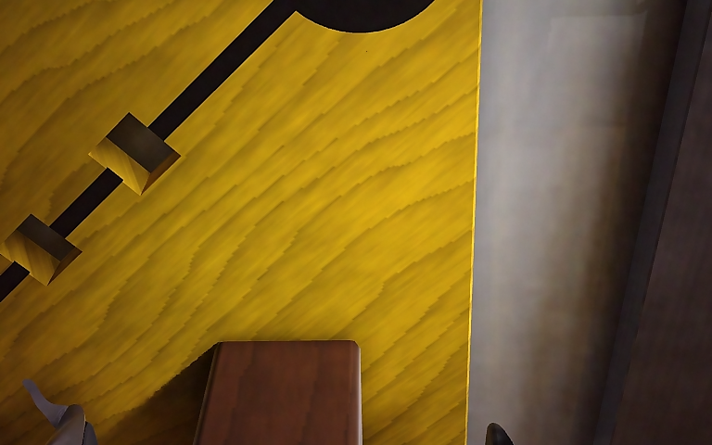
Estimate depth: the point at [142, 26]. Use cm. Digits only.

9.4

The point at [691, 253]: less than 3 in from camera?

nope

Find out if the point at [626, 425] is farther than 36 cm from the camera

nope

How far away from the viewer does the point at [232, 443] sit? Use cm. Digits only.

9.9

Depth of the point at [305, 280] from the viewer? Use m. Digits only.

0.112

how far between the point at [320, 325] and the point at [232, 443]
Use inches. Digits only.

0.9

